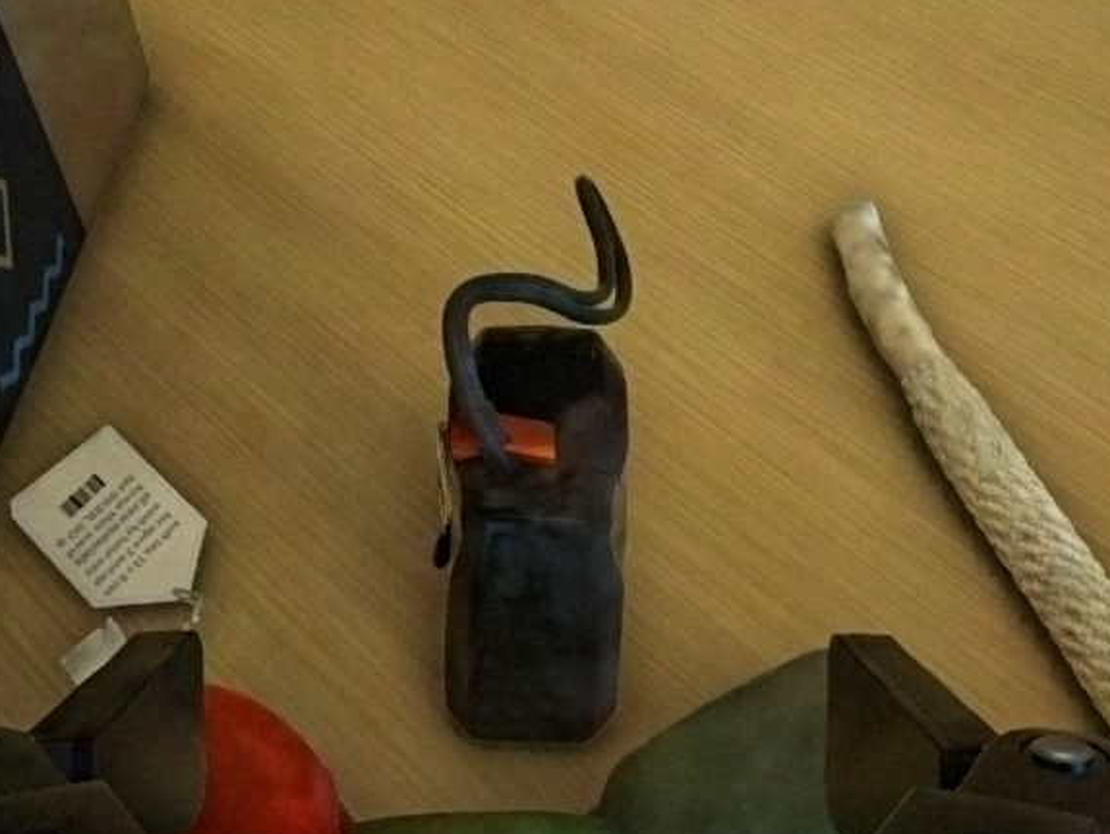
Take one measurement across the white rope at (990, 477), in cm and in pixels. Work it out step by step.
True size ≈ 1.7 cm
Edge pixels: (959, 497), (1022, 457)
Size in the image = √((1022 − 959)² + (497 − 457)²) = 75 px
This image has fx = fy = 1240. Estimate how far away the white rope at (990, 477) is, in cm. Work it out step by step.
Distance from the camera = focal length × true size / size in the image = 1240 × 1.7 / 75 = 28.1 cm
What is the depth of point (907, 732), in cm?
11.5
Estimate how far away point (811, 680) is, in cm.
22.5
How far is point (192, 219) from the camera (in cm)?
35.0
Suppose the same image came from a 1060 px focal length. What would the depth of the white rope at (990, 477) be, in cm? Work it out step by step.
Distance from the camera = focal length × true size / size in the image = 1060 × 1.7 / 75 = 24.0 cm
